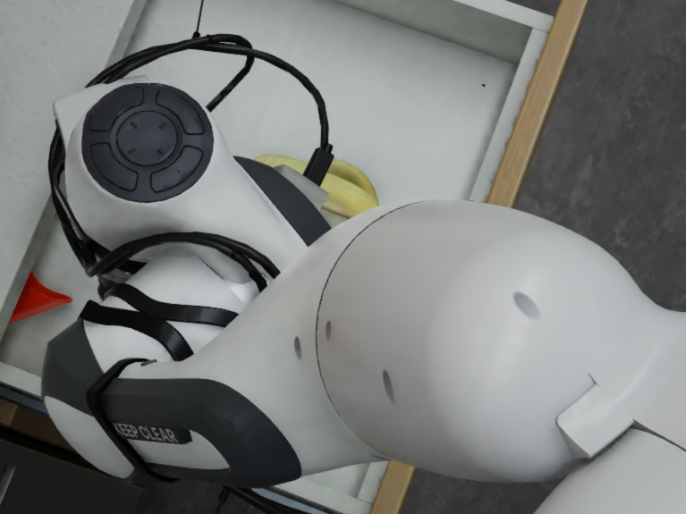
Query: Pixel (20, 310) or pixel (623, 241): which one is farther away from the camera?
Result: pixel (623, 241)
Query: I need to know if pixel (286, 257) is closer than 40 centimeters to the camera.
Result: no
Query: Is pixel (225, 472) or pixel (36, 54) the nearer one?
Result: pixel (225, 472)
